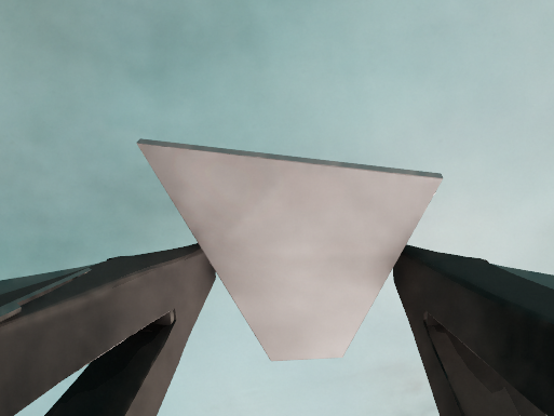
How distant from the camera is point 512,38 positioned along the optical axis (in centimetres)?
15.4

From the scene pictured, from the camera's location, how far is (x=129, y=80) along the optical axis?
17.6cm

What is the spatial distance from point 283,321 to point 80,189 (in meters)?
0.123

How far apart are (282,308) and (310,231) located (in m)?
0.025

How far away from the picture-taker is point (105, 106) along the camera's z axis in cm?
18.2

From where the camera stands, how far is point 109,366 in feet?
0.301

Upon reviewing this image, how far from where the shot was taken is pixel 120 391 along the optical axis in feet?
0.280

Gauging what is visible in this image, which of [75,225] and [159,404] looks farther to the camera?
[75,225]

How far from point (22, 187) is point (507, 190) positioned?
0.206 metres

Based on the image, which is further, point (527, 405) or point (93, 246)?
point (93, 246)

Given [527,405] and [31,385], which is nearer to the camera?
[31,385]

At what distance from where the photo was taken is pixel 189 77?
0.567 ft

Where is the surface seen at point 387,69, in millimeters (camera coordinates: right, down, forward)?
(41, -51, 164)

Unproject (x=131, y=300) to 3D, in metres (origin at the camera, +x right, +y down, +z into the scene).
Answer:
(-0.024, 0.015, 0.079)

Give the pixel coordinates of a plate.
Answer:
(297, 211)

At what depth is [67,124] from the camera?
18.8 cm

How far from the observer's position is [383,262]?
10.9cm

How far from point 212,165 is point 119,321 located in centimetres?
3.8
